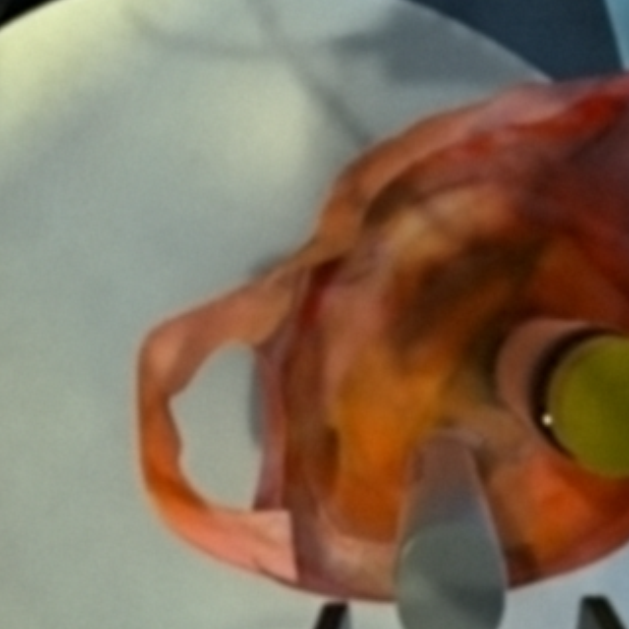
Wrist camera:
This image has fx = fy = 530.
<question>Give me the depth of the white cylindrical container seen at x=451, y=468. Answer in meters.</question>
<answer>approximately 0.172 meters</answer>
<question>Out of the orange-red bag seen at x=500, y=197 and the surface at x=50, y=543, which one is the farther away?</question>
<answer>the surface at x=50, y=543</answer>
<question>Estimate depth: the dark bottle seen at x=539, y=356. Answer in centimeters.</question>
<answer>approximately 15.5 centimeters</answer>
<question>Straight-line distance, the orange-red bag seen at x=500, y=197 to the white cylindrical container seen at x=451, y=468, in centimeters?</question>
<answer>approximately 13.0 centimeters</answer>
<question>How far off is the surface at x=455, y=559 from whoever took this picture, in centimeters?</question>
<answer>approximately 12.3 centimeters</answer>
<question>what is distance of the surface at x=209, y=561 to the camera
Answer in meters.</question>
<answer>approximately 0.263 meters</answer>
